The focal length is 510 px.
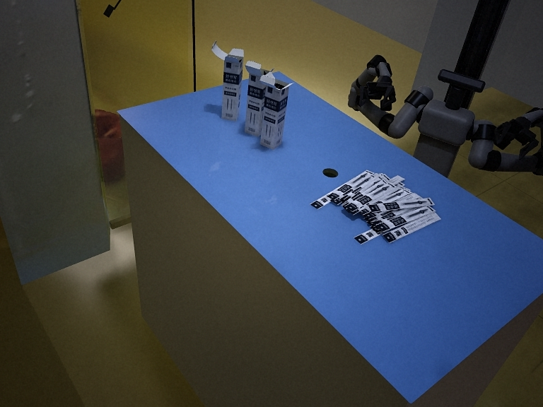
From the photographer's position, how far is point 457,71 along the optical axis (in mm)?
2074

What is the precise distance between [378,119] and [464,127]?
362 mm

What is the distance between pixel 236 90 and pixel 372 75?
2.902 feet

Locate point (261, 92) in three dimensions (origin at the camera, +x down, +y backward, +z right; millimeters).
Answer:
(-293, -1352, -27)

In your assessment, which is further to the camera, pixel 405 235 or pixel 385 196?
pixel 385 196

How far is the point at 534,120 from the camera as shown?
5.913 feet

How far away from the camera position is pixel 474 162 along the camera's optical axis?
203.8cm

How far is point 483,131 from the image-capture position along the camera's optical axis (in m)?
2.034

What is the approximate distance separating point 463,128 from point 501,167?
0.725ft

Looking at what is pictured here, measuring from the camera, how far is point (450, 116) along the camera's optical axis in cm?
204.3

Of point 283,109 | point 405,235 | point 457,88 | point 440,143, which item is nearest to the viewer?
point 405,235

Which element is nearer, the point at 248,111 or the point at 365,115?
the point at 248,111

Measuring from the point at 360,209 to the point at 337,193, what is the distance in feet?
0.266

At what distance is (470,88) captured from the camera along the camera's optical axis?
198.1 cm

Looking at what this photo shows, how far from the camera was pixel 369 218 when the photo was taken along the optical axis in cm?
118.2

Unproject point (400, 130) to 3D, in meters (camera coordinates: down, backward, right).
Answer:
(-0.307, -2.143, 0.542)

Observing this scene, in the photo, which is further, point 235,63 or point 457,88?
point 457,88

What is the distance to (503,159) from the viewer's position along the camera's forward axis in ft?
6.691

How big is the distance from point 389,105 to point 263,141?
819 mm

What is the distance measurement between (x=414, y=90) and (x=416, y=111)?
9.1 centimetres

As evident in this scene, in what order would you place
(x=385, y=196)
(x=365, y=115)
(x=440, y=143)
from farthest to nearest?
(x=365, y=115), (x=440, y=143), (x=385, y=196)

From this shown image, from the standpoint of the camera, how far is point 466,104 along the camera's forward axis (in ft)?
7.024

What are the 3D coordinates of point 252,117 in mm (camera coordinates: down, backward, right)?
(-237, -1408, -54)
